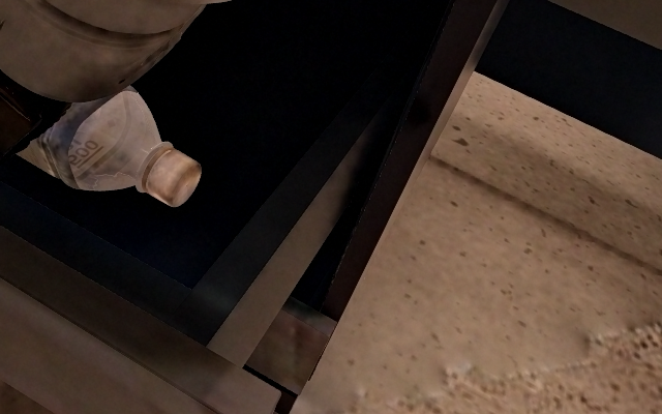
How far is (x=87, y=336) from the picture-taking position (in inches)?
6.75

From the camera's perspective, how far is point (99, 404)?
0.221 m

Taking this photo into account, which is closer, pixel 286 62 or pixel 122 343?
pixel 122 343

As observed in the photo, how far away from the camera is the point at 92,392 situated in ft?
0.705

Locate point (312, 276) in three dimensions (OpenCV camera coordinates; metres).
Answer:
(-0.018, 0.069, 0.510)

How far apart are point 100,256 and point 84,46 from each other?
78 mm

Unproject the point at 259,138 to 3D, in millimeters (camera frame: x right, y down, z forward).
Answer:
(-57, -55, 408)

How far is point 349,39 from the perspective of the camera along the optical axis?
0.537 m

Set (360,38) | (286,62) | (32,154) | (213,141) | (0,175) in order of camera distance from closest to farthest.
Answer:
(32,154), (0,175), (213,141), (286,62), (360,38)

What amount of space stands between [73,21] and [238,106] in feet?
0.831

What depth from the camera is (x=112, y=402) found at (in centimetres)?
21.0

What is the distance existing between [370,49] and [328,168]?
312 mm

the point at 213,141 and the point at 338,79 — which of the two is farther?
the point at 338,79

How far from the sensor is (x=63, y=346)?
0.191 metres

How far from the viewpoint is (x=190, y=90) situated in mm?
427

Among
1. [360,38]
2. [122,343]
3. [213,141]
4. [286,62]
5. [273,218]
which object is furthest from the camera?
[360,38]

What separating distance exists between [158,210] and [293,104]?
0.162 metres

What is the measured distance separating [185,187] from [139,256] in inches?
2.31

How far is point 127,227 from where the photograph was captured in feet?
1.071

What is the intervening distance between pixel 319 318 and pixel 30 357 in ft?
0.887

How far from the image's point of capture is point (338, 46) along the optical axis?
525 millimetres

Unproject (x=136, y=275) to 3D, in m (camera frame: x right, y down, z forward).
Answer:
(-0.075, 0.027, 0.198)

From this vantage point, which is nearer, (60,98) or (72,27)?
(72,27)
